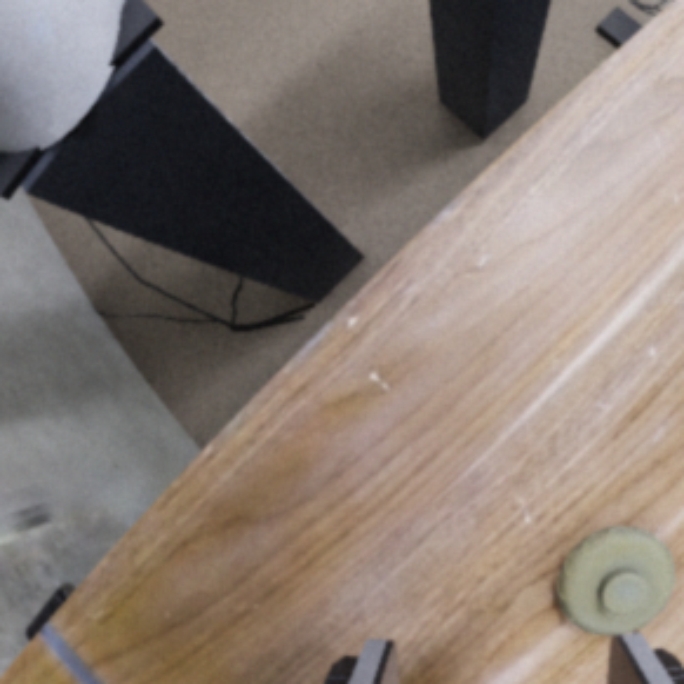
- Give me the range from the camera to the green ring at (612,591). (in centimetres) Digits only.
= 24.8
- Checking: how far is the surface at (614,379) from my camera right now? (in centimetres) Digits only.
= 27.5
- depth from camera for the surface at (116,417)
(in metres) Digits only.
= 1.083
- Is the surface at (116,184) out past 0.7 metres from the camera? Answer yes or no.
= No
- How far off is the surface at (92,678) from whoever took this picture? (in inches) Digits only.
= 13.6
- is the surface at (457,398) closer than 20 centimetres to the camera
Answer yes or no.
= No
